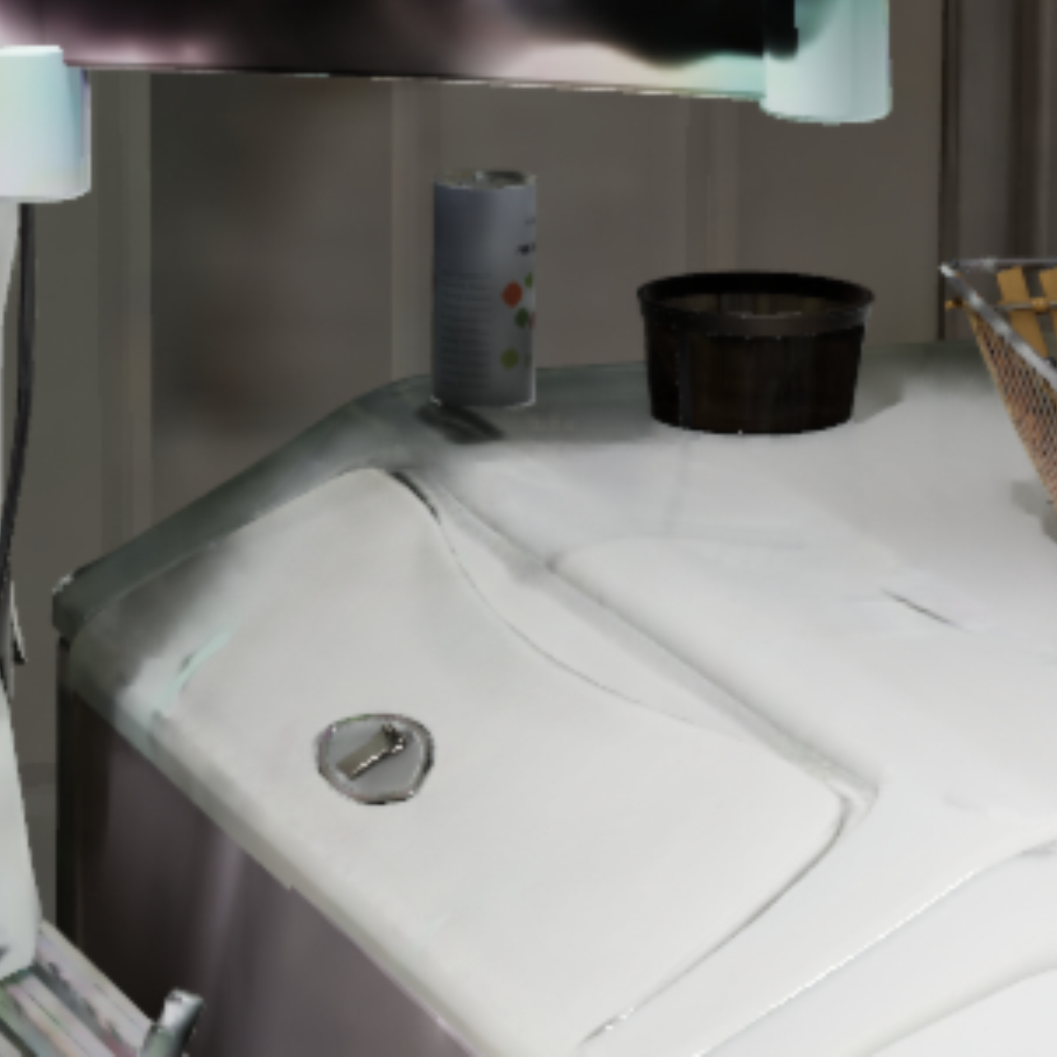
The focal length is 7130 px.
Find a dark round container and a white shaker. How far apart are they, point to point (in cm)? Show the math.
Dark round container: pixel (712, 379), depth ~ 272.3 cm
White shaker: pixel (498, 271), depth ~ 275.4 cm
Gap across the image ~ 9.2 cm
Depth gap = 275.4 - 272.3 = 3.1 cm
Distance = sqrt(gap across the image**2 + depth gap**2) = sqrt(9.2**2 + 3.1**2) = 9.7 cm
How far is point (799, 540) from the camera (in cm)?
256.5
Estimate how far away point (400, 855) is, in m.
2.41
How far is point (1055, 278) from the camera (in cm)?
256.8
